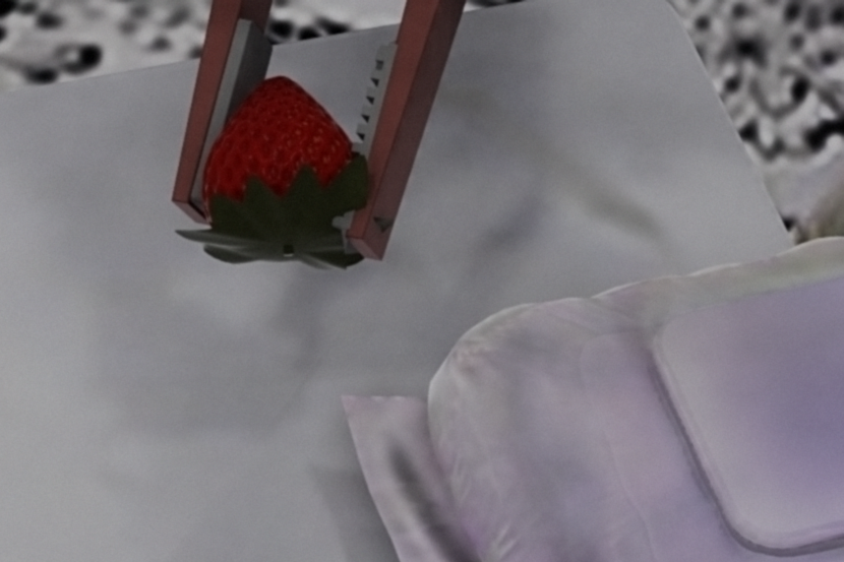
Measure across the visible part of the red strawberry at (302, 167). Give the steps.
True span ~ 3.4 cm
Edge pixels: (262, 260), (327, 111)
Span in the image = sqrt((327 - 262)**2 + (260 - 111)**2) = 163 px
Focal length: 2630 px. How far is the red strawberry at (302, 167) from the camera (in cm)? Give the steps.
Depth = focal length * true span / span in the image = 2630 * 3.4 / 163 = 54.9 cm
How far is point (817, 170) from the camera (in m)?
1.010
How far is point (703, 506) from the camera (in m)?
0.503
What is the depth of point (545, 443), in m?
0.518
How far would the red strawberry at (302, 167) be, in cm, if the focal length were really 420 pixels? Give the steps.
Depth = focal length * true span / span in the image = 420 * 3.4 / 163 = 8.8 cm
